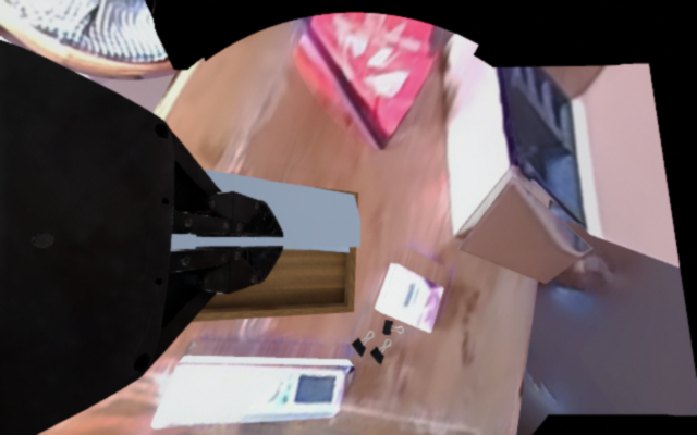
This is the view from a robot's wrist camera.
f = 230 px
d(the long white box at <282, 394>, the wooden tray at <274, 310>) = 3.9 inches
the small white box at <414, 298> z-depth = 13.5 inches
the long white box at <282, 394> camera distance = 10.6 inches
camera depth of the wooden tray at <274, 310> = 10.6 inches
